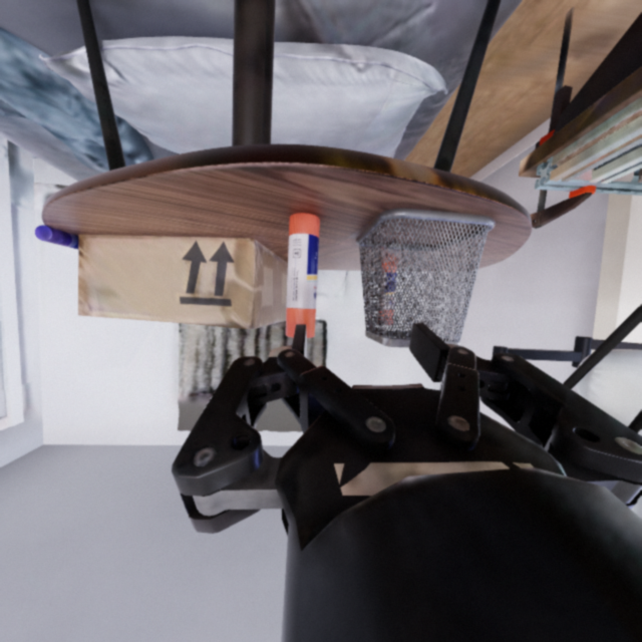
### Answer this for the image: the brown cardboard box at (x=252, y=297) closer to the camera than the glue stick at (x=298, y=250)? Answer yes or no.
No

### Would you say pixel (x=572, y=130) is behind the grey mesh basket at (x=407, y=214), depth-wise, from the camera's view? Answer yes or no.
Yes

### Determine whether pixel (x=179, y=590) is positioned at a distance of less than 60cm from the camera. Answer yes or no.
No

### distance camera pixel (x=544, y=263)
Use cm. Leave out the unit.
132.7

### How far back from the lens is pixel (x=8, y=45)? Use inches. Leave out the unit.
21.5

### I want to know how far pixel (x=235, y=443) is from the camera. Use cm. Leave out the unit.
7.3

